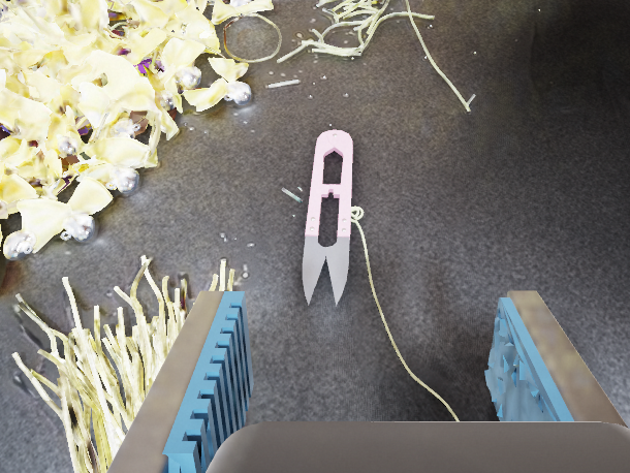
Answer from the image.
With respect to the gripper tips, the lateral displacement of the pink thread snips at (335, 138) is one centimetre left.
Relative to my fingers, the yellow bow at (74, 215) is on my left.
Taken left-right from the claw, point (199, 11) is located ten centimetres left.
